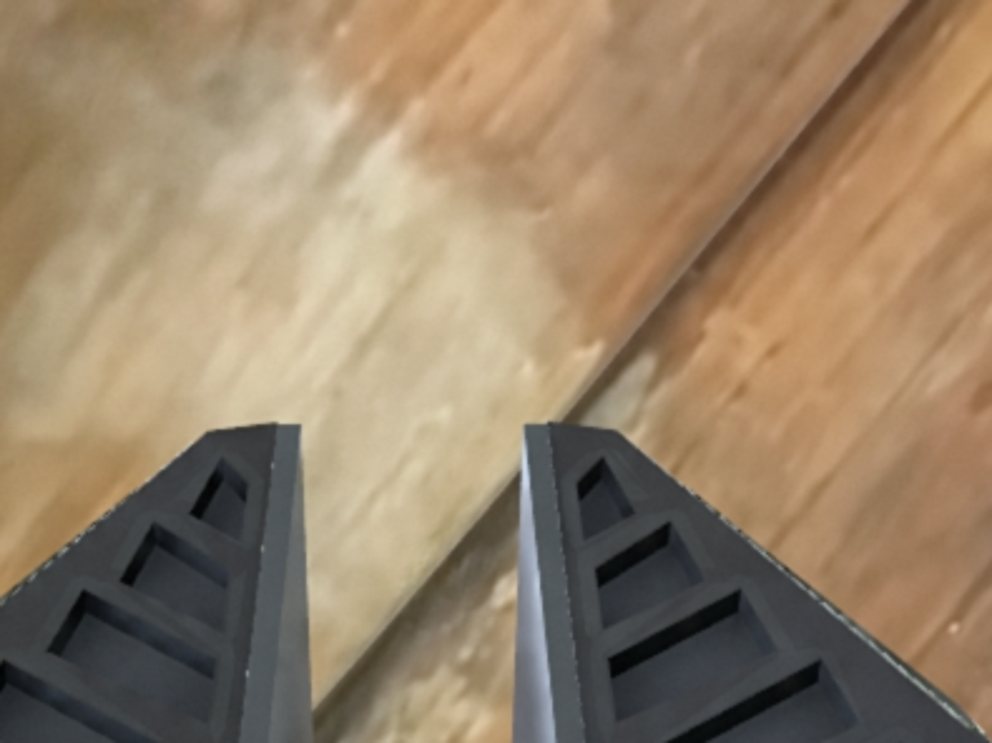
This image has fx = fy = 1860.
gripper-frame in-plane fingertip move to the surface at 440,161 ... right 3 mm; down 42 mm
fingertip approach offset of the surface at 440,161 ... 117 mm
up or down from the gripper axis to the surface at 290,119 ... down
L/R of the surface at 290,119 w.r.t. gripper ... left
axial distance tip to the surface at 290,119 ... 111 mm
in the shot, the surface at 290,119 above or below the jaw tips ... above
